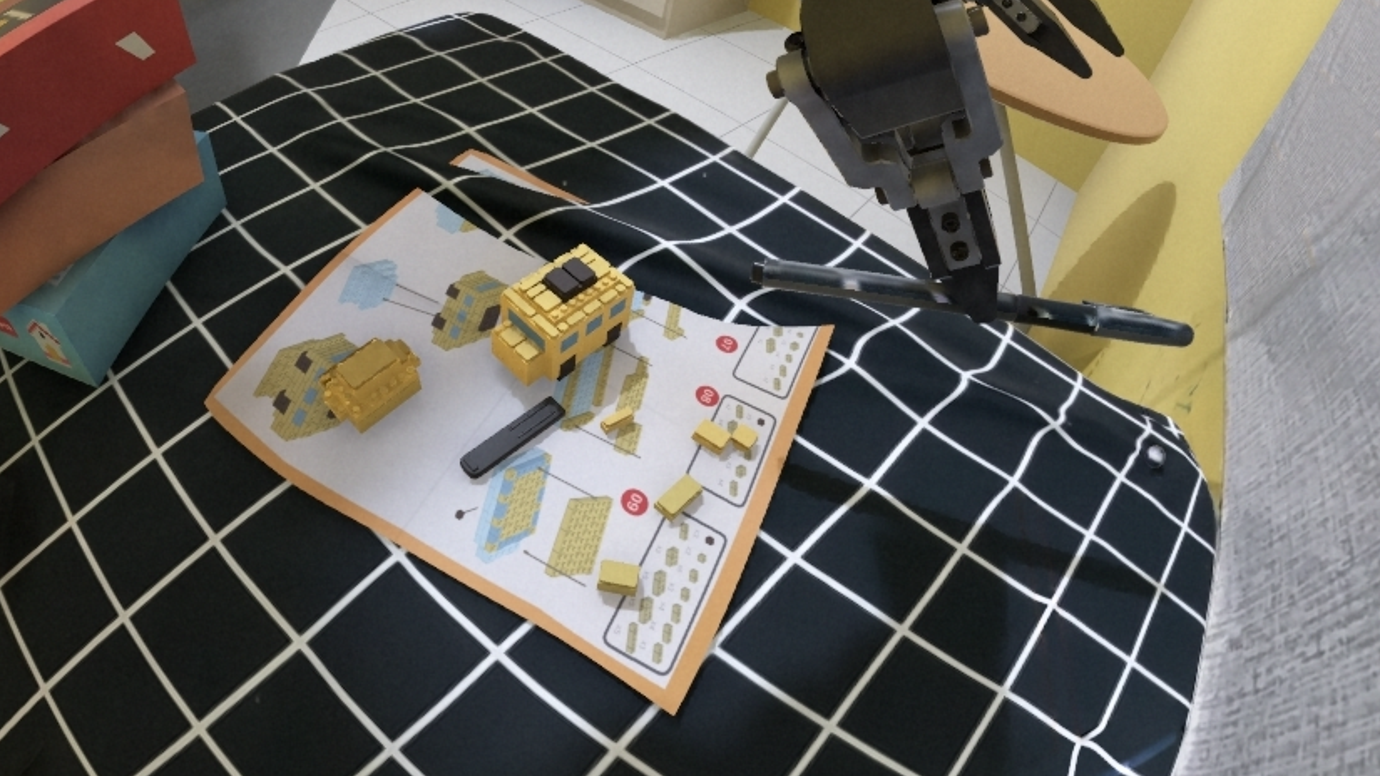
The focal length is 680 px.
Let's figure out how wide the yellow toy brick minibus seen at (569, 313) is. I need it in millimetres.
35
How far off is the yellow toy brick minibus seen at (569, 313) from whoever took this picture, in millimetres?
220
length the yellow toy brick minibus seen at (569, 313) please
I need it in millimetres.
53
